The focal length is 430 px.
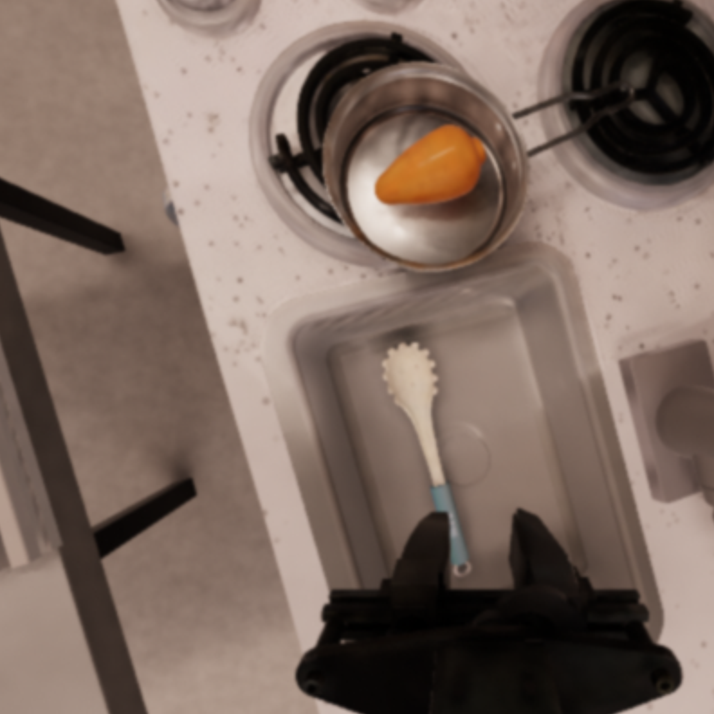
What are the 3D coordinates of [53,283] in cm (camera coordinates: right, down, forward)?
(-48.1, -13.0, 92.4)

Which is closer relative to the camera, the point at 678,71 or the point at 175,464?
the point at 678,71

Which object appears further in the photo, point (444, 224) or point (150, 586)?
point (150, 586)

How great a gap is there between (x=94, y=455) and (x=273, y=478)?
0.771 meters

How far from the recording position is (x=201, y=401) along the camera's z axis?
892 mm

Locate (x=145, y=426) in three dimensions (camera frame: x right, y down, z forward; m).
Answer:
(-0.336, 0.124, 0.904)

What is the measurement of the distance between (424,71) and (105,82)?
0.915m

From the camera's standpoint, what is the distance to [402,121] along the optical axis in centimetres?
22.4

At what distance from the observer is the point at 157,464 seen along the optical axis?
90.1 centimetres

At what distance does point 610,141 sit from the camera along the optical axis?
0.211 meters

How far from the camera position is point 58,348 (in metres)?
0.923

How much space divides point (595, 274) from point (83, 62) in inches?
40.27

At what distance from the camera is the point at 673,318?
0.222 meters

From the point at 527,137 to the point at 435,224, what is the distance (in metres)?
0.087

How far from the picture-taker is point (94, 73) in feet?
3.011

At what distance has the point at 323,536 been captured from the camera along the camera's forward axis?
0.247 meters
